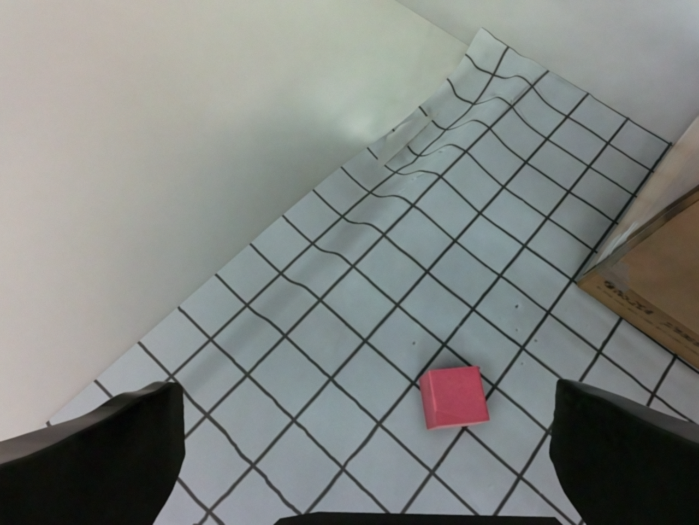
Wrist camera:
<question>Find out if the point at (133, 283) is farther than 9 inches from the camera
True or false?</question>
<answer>True</answer>
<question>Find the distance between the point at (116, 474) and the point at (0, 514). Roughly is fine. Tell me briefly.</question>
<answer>My estimate is 1 inch.</answer>
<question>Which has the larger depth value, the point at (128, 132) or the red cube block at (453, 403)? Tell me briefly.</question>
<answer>The point at (128, 132) lies farther out.</answer>
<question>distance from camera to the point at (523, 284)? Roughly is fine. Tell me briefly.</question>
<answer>15 inches, roughly.</answer>
